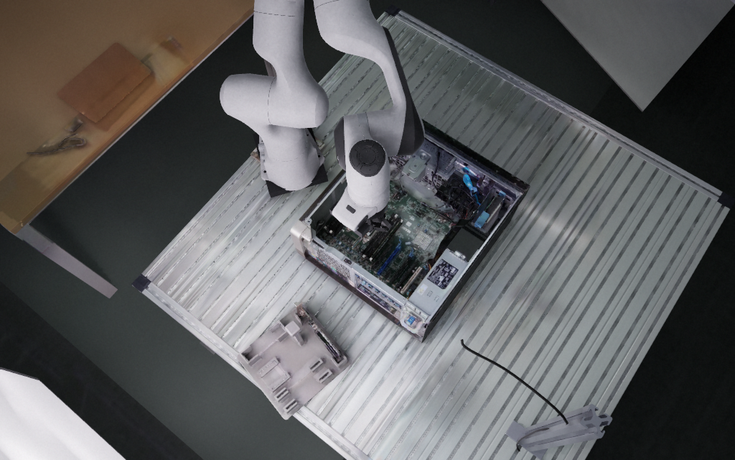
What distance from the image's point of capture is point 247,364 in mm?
1540

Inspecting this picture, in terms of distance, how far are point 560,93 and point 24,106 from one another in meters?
2.216

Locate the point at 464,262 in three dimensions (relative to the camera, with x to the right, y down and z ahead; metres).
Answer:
(0.236, 0.079, 1.463)

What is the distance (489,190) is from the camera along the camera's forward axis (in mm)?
1616

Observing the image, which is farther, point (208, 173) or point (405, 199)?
point (208, 173)

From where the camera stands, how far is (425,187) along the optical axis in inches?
67.50

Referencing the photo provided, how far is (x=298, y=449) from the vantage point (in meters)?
2.252

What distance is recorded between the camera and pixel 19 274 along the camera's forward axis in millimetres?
2540

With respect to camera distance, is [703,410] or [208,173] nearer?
[703,410]

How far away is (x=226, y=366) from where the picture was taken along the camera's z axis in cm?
237.5

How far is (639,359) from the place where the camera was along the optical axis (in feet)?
5.033

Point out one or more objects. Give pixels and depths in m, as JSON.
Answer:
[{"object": "hard drive", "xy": [491, 210], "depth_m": 1.518}, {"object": "gpu", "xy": [336, 353], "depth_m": 1.473}, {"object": "reddish-brown rectangular slab", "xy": [92, 94], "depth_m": 1.965}]

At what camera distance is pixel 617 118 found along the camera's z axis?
277.3cm

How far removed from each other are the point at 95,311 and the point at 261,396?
2.578 feet

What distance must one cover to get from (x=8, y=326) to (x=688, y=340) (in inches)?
107.60

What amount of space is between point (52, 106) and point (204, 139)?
86.5cm

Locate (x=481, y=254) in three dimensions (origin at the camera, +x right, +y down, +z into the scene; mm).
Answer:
(287, 62, 1510)

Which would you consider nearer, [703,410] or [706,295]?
[703,410]
